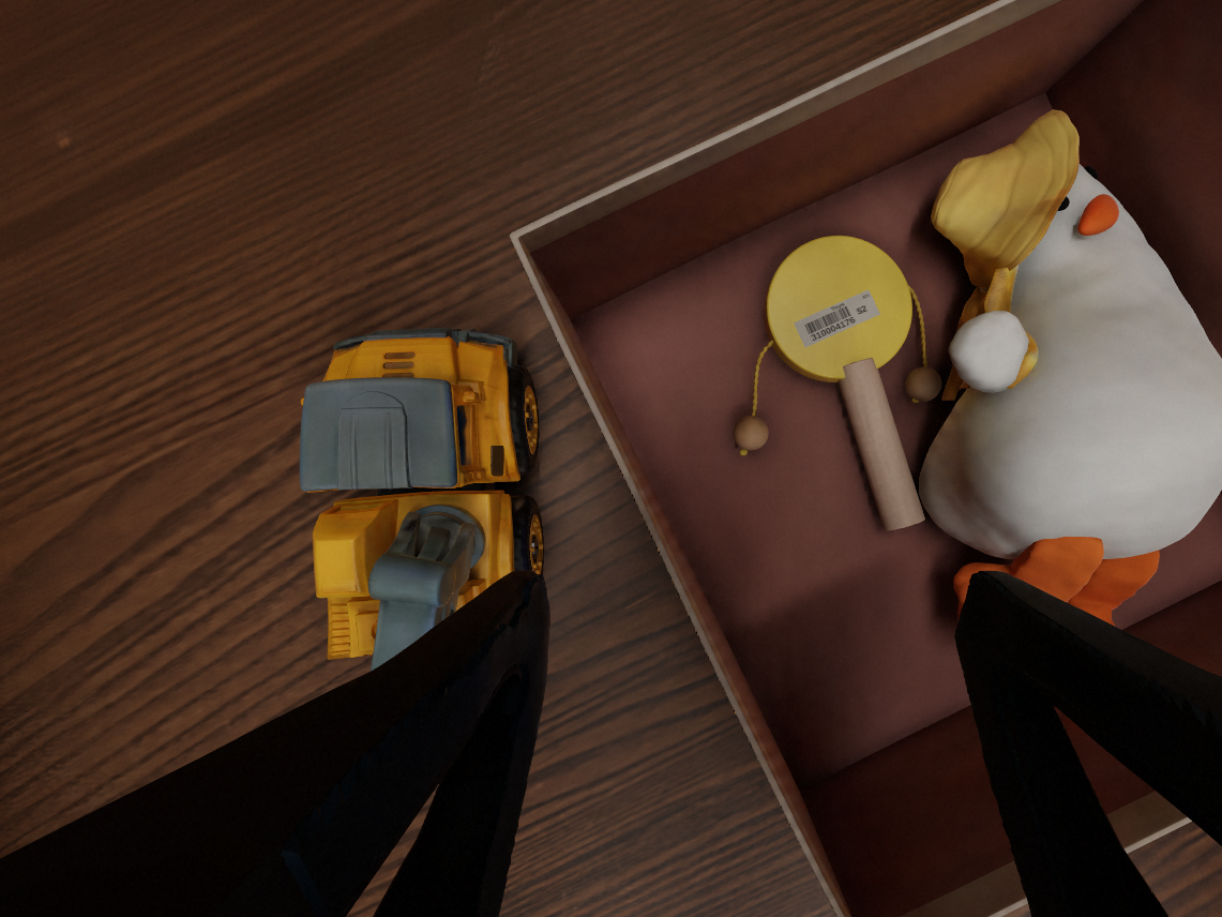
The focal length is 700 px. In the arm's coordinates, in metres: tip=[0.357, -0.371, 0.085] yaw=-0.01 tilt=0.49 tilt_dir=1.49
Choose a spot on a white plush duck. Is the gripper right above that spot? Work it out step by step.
White plush duck: at (1043, 422)
Where the gripper would land: (698, 523)
Offset right in the picture ~ 0.084 m
Offset up in the picture ~ 0.032 m
Picture right, in the arm's axes = (cos(yaw), sin(yaw)) = (cos(-0.01), sin(-0.01)) = (1.000, -0.010)
Picture up, in the arm's axes = (-sin(yaw), cos(yaw)) = (0.010, 1.000)
Move = offset right * picture right + offset up * picture up = 0.084 * (1.000, -0.010) + 0.032 * (0.010, 1.000) = (0.084, 0.031) m
Goal = tip + move = (0.357, -0.371) + (0.084, 0.031) = (0.441, -0.340) m
Distance to move = sqrt(0.084**2 + 0.031**2) = 0.090 m
Lined up (within 0.02 m)? 0.090 >= 0.02, so no
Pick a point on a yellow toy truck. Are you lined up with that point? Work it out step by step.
Yellow toy truck: at (380, 410)
Where the gripper would land: (698, 523)
Offset right in the picture ~ -0.084 m
Offset up in the picture ~ 0.034 m
Picture right, in the arm's axes = (cos(yaw), sin(yaw)) = (cos(-0.01), sin(-0.01)) = (1.000, -0.010)
Picture up, in the arm's axes = (-sin(yaw), cos(yaw)) = (0.010, 1.000)
Move = offset right * picture right + offset up * picture up = -0.084 * (1.000, -0.010) + 0.034 * (0.010, 1.000) = (-0.084, 0.035) m
Goal = tip + move = (0.357, -0.371) + (-0.084, 0.035) = (0.273, -0.336) m
Distance to move = sqrt((-0.084)**2 + 0.035**2) = 0.091 m
Lined up (within 0.02 m)? 0.091 >= 0.02, so no
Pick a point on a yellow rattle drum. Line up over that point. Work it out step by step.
Yellow rattle drum: at (854, 327)
Where the gripper would land: (698, 523)
Offset right in the picture ~ 0.051 m
Offset up in the picture ~ 0.067 m
Picture right, in the arm's axes = (cos(yaw), sin(yaw)) = (cos(-0.01), sin(-0.01)) = (1.000, -0.010)
Picture up, in the arm's axes = (-sin(yaw), cos(yaw)) = (0.010, 1.000)
Move = offset right * picture right + offset up * picture up = 0.051 * (1.000, -0.010) + 0.067 * (0.010, 1.000) = (0.052, 0.066) m
Goal = tip + move = (0.357, -0.371) + (0.052, 0.066) = (0.409, -0.305) m
Distance to move = sqrt(0.052**2 + 0.066**2) = 0.084 m
Lined up to begin with (within 0.02 m)? 0.084 >= 0.02, so no
